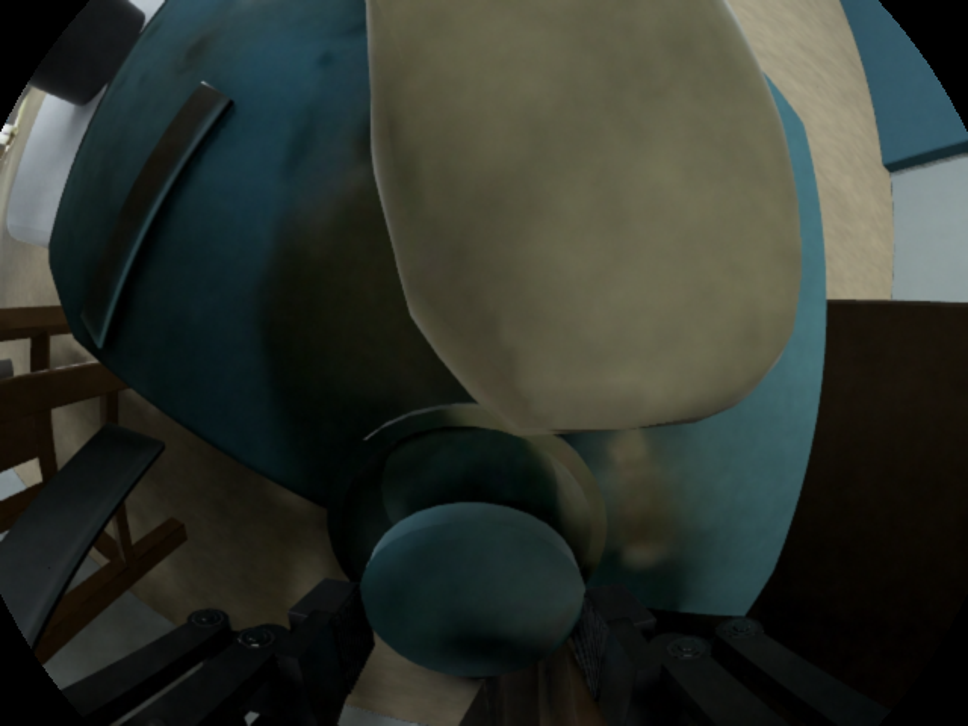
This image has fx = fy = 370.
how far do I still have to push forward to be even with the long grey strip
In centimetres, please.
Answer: 1.6 cm
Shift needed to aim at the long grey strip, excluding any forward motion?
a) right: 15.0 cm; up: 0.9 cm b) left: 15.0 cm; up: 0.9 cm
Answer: b
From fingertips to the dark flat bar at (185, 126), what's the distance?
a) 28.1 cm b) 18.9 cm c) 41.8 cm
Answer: b
